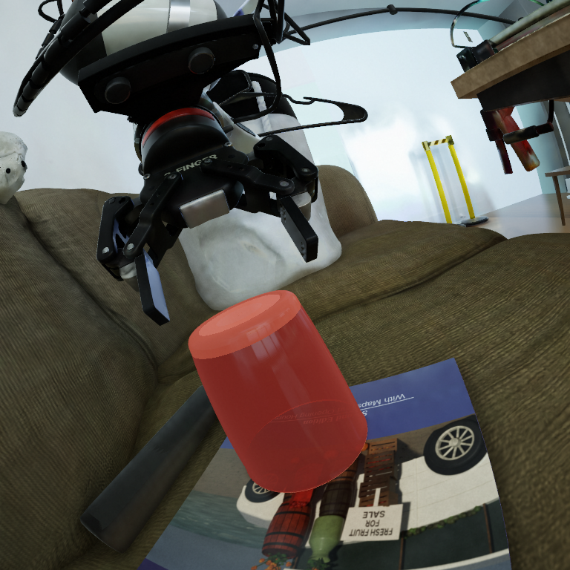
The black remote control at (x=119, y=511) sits 117 millimetres from the camera.
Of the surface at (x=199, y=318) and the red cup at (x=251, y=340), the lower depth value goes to the red cup at (x=251, y=340).
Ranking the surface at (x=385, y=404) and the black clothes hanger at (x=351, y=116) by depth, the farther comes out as the black clothes hanger at (x=351, y=116).
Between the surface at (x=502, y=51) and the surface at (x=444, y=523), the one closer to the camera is the surface at (x=444, y=523).
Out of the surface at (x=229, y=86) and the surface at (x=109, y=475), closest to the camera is the surface at (x=109, y=475).
